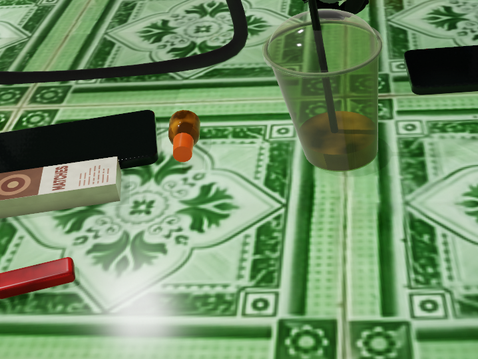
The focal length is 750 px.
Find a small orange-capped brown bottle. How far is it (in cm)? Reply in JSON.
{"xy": [184, 120], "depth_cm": 86.6}
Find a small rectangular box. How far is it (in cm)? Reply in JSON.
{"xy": [84, 174], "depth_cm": 82.0}
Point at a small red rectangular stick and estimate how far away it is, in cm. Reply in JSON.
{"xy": [20, 278], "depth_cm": 71.1}
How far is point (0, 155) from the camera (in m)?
0.889
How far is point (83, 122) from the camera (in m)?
0.930
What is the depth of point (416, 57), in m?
0.979
